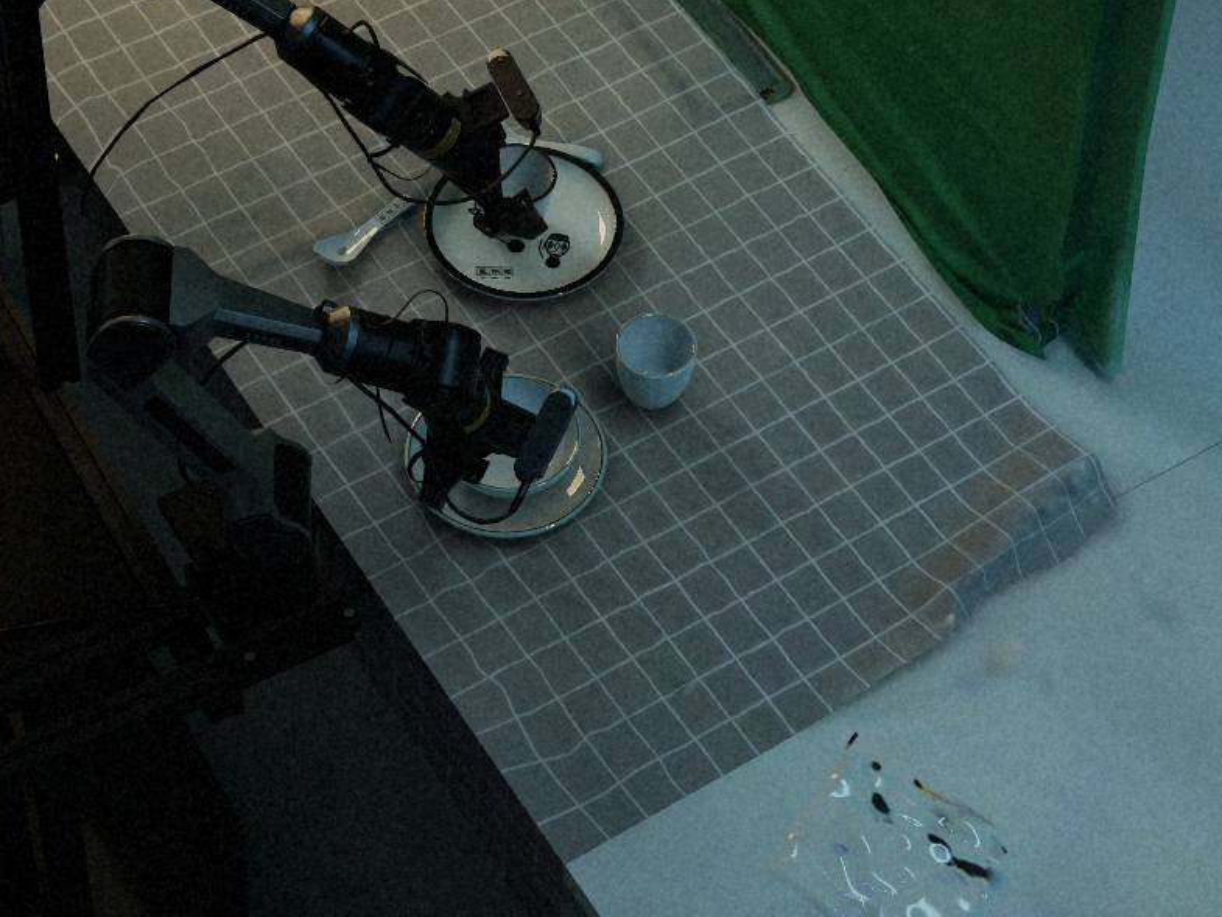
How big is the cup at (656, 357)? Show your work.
Actual span ≈ 8.8 cm
Edge pixels: (656, 312), (656, 409)
Span in the image = 409 − 312 = 97 px
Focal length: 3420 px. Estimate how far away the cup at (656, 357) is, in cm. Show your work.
Depth = focal length × actual span / span in the image = 3420 × 8.8 / 97 = 310.3 cm
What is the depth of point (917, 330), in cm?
324.1
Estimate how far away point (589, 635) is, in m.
2.982
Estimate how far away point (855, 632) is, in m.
3.013
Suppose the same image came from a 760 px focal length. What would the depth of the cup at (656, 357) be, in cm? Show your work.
Depth = focal length × actual span / span in the image = 760 × 8.8 / 97 = 68.9 cm
